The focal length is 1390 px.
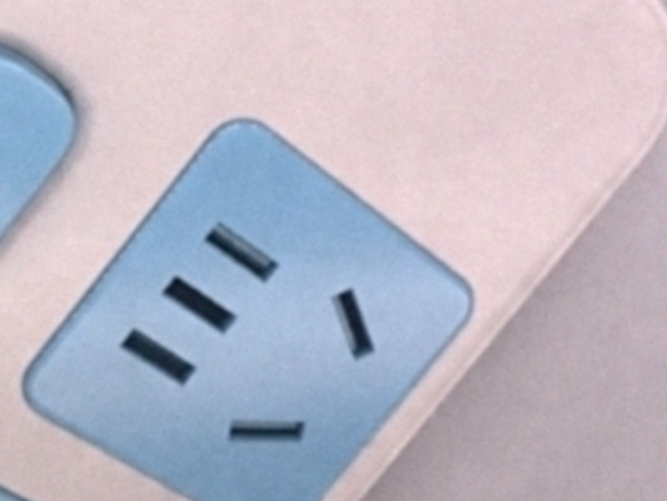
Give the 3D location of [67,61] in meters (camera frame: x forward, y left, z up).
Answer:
(0.120, 0.023, 0.016)

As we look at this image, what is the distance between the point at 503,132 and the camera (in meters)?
0.136

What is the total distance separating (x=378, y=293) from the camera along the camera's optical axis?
0.137m

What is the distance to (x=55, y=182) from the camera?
0.404 ft

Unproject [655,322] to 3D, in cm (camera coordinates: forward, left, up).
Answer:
(18.8, -4.4, -1.0)

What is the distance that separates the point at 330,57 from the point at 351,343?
3.0 cm

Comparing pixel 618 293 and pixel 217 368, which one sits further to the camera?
pixel 618 293

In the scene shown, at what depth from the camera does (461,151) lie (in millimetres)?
135

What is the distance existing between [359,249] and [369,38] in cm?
2.0

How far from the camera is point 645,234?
0.597ft

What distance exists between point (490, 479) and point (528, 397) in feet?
0.042

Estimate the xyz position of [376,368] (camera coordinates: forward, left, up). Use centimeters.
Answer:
(14.0, -0.4, -1.2)

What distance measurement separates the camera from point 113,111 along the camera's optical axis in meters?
0.122

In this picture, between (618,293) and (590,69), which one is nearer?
(590,69)

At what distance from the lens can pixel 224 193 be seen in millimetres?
128

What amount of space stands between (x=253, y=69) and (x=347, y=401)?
3.6 centimetres

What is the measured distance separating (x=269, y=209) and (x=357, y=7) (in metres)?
0.020

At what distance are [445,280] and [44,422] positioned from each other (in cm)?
4.1

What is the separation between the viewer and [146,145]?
12.4 cm

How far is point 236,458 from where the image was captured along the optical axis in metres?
0.139

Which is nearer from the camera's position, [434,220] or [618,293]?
[434,220]
